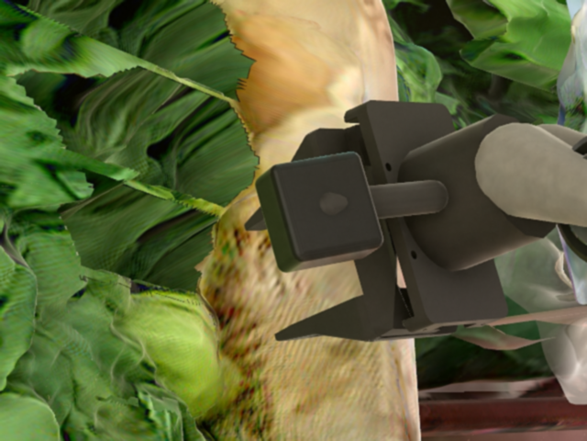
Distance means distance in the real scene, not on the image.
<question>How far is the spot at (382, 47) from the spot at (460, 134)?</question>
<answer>19.7 centimeters.</answer>
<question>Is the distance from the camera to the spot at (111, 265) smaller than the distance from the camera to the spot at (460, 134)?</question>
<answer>No.</answer>
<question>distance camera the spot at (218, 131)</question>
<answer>122.4 centimeters.</answer>
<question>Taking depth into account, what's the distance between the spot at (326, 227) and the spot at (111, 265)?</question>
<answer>28.3 centimeters.</answer>
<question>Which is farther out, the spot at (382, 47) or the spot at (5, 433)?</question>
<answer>The spot at (382, 47).</answer>
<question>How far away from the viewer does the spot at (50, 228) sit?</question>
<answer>111.9 centimeters.</answer>
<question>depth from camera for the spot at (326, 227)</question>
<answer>96.2 centimeters.</answer>
